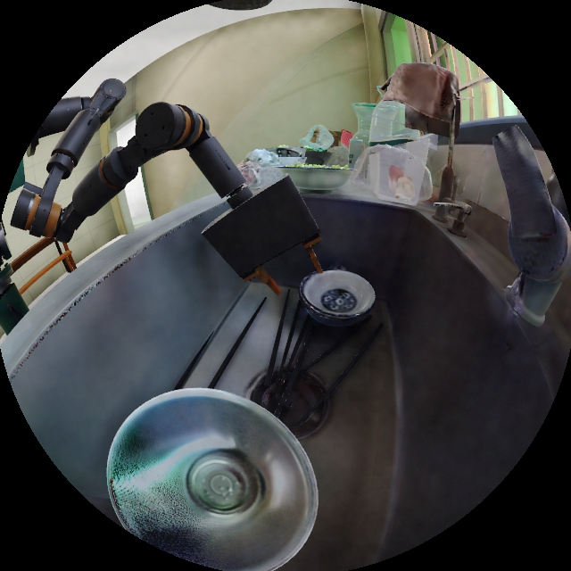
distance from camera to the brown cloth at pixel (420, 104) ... 15.5 cm
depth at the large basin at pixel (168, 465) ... 14.2 cm
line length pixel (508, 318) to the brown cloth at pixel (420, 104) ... 29.1 cm
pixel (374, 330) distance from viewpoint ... 34.8 cm
